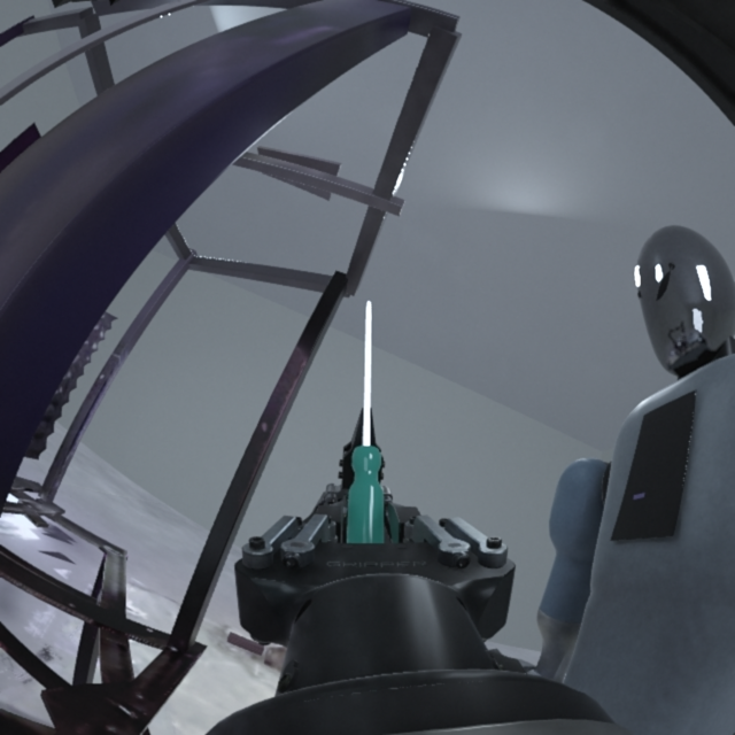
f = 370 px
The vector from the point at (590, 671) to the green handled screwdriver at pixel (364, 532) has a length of 25.4 cm.
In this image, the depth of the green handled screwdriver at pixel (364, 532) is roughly 20.2 cm.
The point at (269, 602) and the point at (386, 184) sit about 33.8 cm from each other.
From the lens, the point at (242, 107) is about 8.4 cm away.
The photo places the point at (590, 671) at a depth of 20.1 cm.
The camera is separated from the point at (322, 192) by 37.1 cm.
